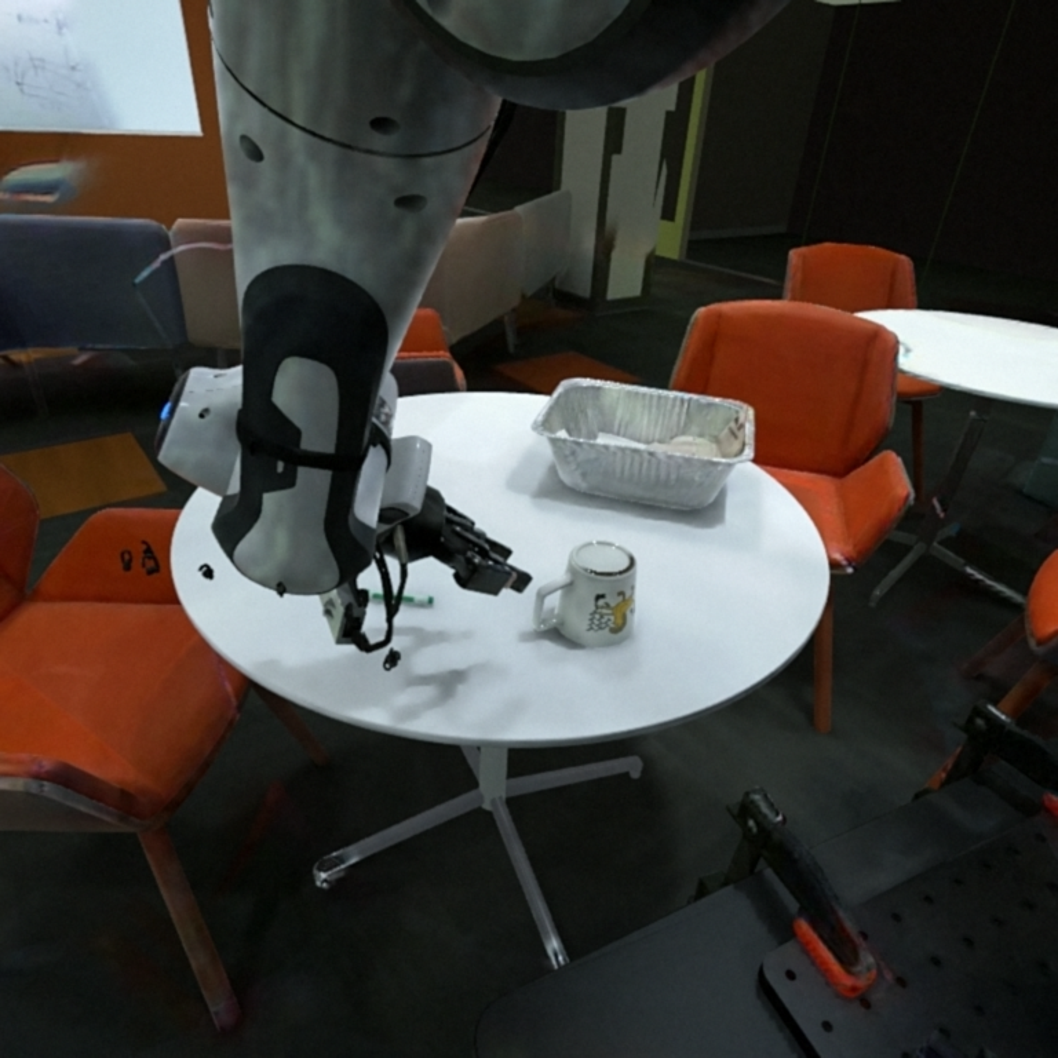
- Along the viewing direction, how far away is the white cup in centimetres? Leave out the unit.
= 75.4
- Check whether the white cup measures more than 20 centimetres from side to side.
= no
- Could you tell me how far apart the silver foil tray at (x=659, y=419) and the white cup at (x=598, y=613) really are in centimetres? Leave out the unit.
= 54.7
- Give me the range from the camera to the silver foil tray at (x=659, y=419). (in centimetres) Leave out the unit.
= 120.0
